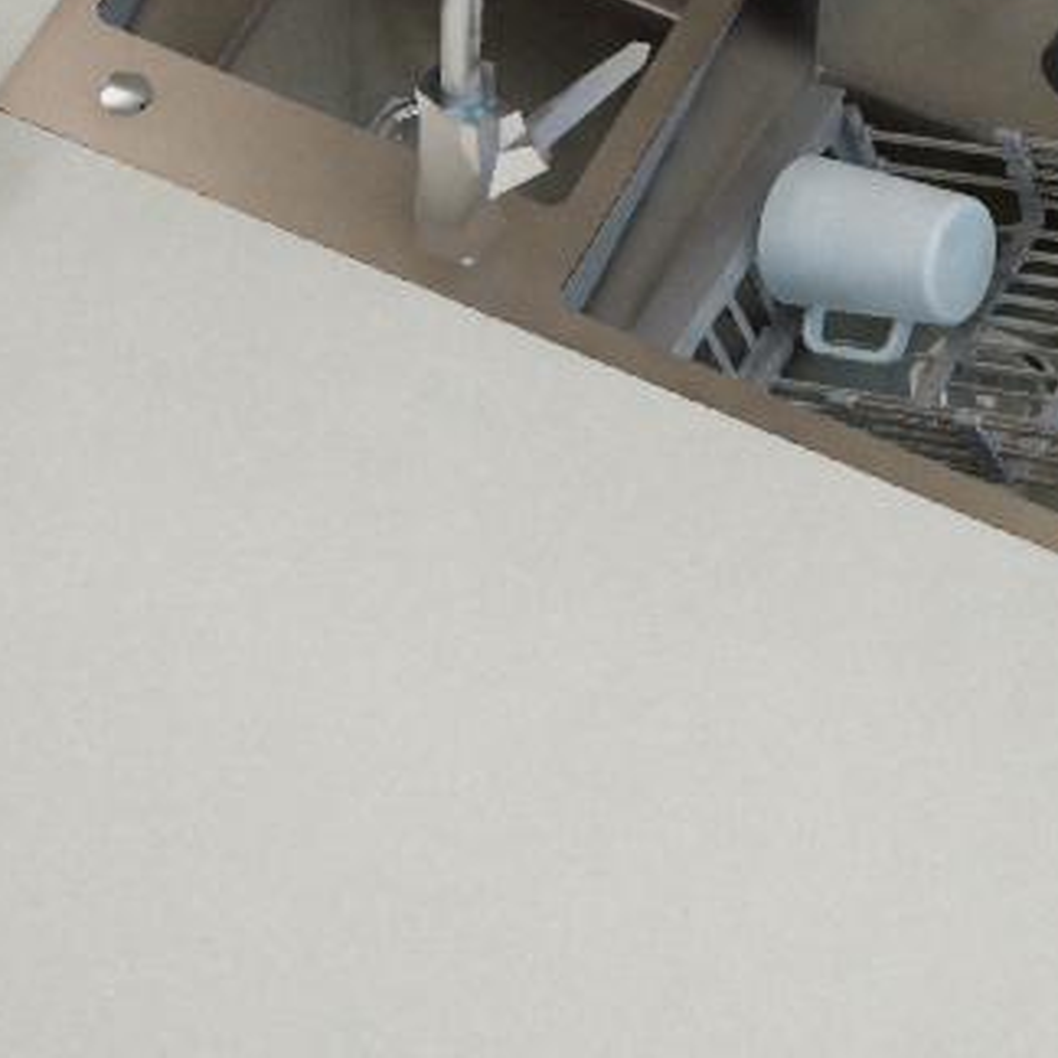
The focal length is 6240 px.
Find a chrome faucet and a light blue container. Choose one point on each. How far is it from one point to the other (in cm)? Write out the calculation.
Chrome faucet: at (458, 194), depth: about 337.0 cm
Light blue container: at (827, 233), depth: about 356.1 cm
Gap across the image: about 21.0 cm
Depth gap = 356.1 - 337.0 = 19.1 cm
Distance = sqrt(gap across the image^2 + depth gap^2) = sqrt(21.0^2 + 19.1^2) = 28.4 cm
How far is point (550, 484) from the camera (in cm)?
333.4
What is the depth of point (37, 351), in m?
3.379
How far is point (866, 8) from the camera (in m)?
3.700
